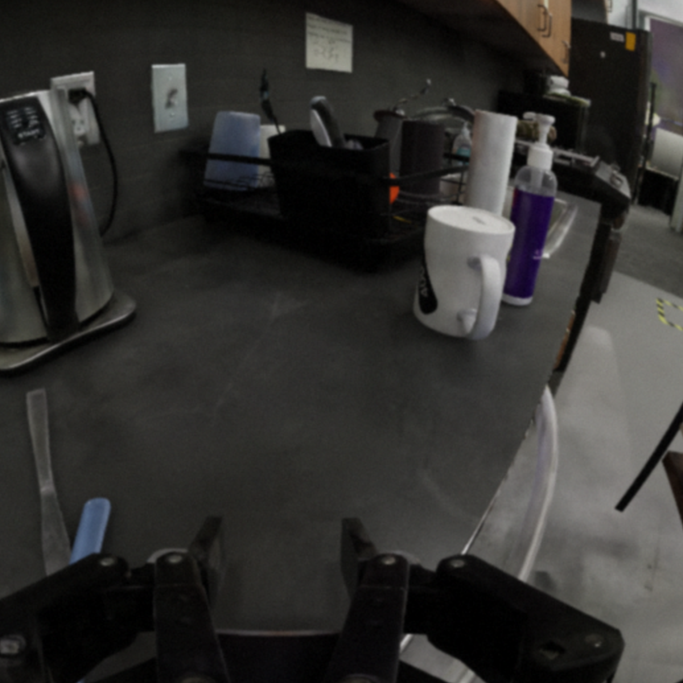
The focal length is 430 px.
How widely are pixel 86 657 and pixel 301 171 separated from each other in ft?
1.59

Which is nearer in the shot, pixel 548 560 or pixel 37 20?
pixel 37 20

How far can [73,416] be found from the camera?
27.7 centimetres

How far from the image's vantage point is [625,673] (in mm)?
740

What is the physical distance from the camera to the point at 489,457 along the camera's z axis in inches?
10.89

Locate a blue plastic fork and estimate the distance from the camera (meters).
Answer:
(94, 517), 0.206 meters

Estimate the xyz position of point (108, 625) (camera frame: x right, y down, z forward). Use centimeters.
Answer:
(-6.0, 7.7, 8.7)

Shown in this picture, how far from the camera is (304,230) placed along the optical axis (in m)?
0.53

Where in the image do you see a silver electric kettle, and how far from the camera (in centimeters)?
[24,139], 21.2 centimeters

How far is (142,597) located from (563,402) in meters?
1.91

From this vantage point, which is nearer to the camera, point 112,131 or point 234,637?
point 234,637

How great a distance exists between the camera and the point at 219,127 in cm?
59.1

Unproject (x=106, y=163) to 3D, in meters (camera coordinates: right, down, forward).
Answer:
(-0.338, -0.266, 0.532)

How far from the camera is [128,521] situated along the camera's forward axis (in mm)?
212

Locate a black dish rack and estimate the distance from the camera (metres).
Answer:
(307,169), 0.465 metres

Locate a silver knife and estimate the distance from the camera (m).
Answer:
(61, 544), 0.186 m

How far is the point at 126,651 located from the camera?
0.15 metres

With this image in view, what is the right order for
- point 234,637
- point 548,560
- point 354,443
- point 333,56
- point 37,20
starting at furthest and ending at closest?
point 548,560, point 333,56, point 37,20, point 354,443, point 234,637

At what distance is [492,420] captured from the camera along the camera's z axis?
308mm

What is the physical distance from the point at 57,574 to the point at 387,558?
0.09m

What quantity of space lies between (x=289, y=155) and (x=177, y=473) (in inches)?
14.90
